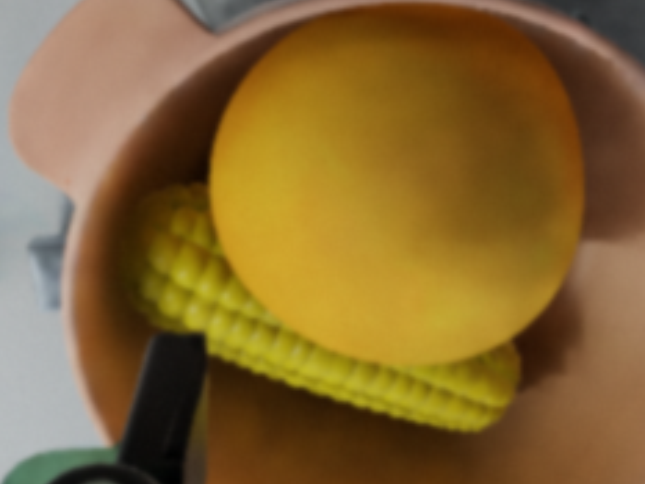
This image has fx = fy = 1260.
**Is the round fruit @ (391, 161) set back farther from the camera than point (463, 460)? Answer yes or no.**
no

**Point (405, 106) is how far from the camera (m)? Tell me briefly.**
The depth is 0.199 m.

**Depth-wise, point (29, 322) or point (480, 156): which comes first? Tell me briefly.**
point (480, 156)

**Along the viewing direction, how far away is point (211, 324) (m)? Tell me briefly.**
0.237 m from the camera.

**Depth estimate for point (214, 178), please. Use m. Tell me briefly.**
It's 0.220 m away.

